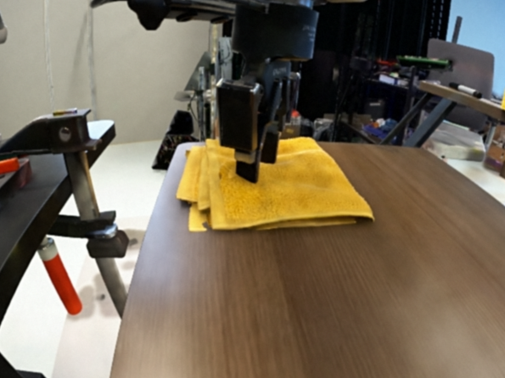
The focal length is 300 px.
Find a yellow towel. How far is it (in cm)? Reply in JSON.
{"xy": [281, 195], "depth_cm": 28.5}
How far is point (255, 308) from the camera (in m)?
0.186
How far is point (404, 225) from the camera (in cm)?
28.3
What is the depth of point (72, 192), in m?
0.195
